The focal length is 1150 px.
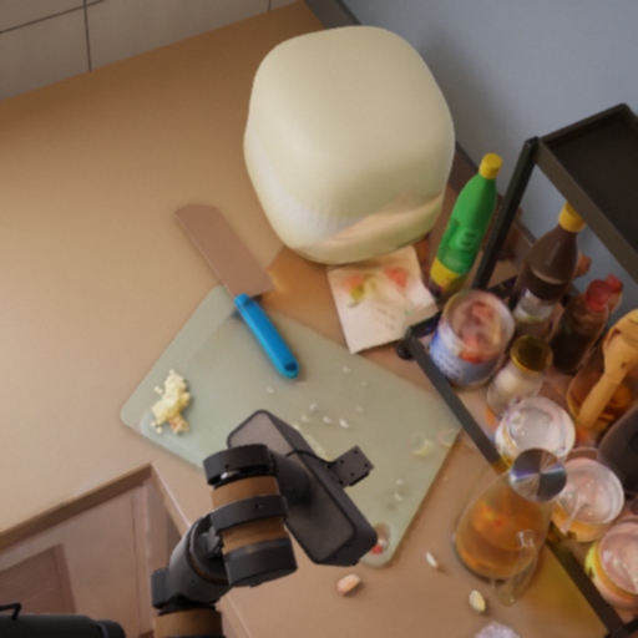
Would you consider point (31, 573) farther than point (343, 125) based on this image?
Yes

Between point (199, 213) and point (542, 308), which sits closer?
point (542, 308)

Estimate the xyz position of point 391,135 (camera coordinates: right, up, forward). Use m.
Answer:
(0.088, 0.221, 1.382)

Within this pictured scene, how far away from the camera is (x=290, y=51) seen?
4.725ft

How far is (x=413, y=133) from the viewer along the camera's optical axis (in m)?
1.389

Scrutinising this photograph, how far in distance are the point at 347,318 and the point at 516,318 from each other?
0.724 feet

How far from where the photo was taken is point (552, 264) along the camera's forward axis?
1.294 metres

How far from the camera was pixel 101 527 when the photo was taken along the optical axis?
1.505 meters

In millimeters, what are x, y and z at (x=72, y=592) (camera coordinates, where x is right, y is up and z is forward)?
(-351, -390, 1639)

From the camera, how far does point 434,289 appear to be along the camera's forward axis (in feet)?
4.908

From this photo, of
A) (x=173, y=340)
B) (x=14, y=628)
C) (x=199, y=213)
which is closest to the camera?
(x=14, y=628)

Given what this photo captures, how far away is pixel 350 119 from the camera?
1383 millimetres

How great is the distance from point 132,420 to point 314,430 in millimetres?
218

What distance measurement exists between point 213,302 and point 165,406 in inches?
6.63

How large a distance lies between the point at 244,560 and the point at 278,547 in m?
0.026

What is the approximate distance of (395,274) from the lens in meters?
1.509

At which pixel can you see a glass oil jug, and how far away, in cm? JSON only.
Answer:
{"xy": [521, 518], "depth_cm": 119.7}

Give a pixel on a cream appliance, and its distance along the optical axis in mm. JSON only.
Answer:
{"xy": [333, 152], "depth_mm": 1364}

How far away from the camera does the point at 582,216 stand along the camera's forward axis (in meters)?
1.182
